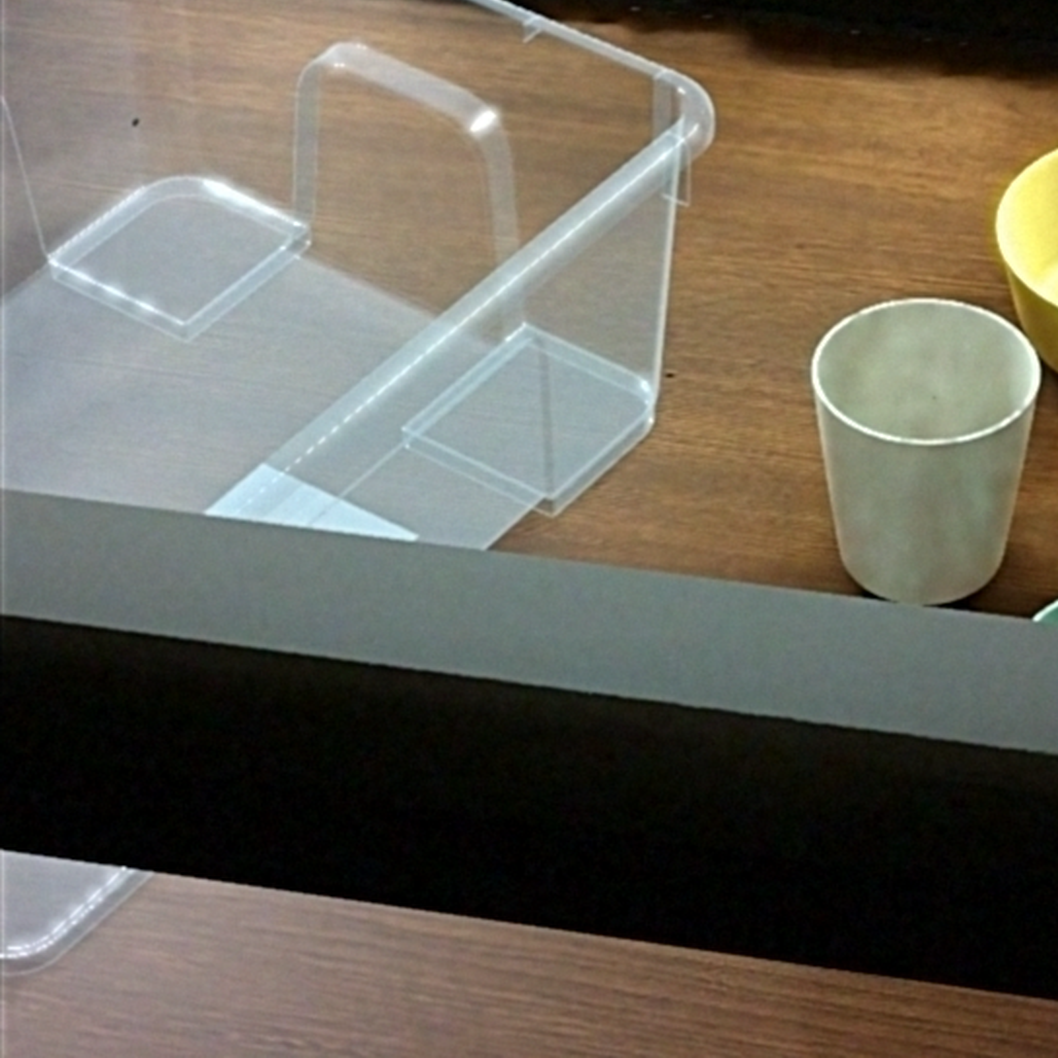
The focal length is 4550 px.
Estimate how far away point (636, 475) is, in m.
1.622
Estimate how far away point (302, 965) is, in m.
1.444
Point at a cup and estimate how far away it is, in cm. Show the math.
Location: (928, 526)
Edge pixels: (884, 596), (939, 301)
Span in pixels = √((939 - 884)² + (596 - 301)²) = 300 px
Real span ≈ 10.3 cm
Distance from the camera = focal length · real span / span in pixels = 4550 · 10.3 / 300 = 156.2 cm
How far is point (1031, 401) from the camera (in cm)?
151.7
